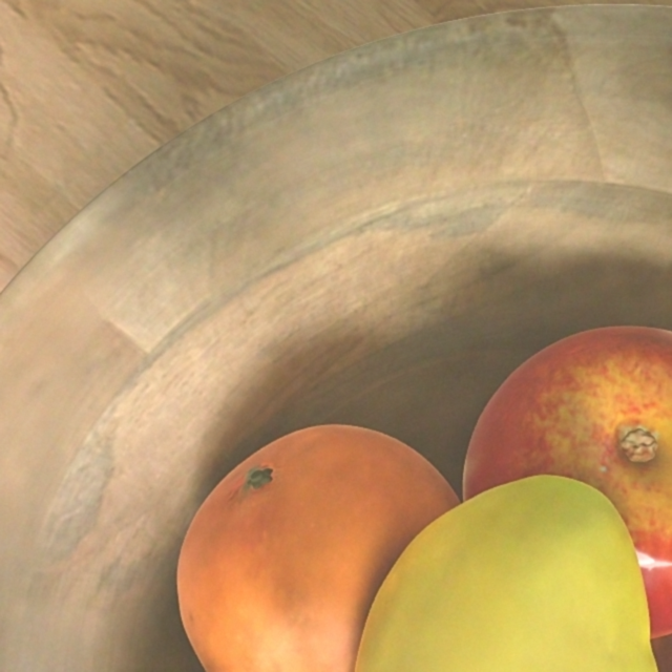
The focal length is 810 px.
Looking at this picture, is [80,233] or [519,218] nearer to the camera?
[80,233]

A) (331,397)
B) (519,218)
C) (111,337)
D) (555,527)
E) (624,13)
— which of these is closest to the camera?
(555,527)

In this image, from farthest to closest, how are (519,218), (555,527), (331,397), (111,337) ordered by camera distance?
(331,397), (519,218), (111,337), (555,527)

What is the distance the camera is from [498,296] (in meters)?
0.23

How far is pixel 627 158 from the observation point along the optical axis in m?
0.20

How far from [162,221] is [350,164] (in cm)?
4.6

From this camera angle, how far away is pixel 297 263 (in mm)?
208

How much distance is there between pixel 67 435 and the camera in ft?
0.64

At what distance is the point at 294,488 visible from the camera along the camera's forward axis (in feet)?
0.60

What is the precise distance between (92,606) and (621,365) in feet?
0.48

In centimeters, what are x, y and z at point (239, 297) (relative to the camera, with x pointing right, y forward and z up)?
(-2.5, 20.7, 1.0)

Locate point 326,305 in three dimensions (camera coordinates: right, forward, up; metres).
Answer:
(-0.003, 0.220, 0.008)

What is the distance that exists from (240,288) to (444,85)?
7.0 cm

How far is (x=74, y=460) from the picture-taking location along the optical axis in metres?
0.20

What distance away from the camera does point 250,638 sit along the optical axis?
0.17 metres

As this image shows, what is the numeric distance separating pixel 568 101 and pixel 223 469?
133mm

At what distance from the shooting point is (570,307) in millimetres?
230

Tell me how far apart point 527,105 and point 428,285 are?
5.8cm

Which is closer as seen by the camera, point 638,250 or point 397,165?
point 397,165

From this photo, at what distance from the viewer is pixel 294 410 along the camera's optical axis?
23.4 cm

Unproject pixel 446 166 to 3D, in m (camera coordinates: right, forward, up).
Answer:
(0.027, 0.198, 0.041)

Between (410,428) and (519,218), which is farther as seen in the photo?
(410,428)

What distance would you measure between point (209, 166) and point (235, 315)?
4.6 cm
